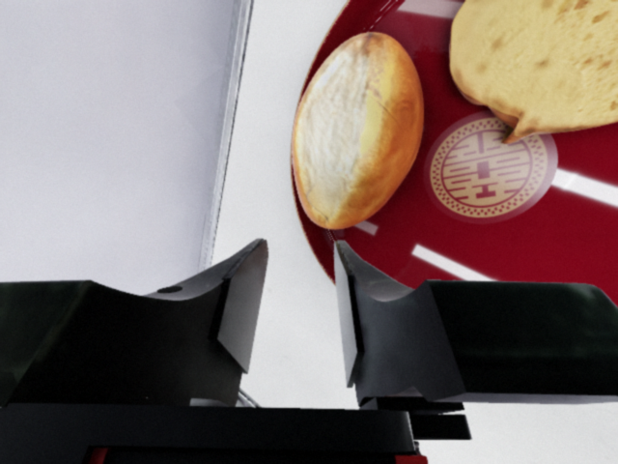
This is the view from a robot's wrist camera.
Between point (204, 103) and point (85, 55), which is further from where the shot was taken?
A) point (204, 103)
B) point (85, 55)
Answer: A)
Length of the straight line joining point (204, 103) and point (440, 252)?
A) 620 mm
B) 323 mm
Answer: B)
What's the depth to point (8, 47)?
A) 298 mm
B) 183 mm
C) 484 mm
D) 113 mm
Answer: B)
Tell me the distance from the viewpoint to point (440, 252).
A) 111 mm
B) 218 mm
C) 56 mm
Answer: B)
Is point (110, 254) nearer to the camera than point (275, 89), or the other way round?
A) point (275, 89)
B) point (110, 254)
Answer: A)
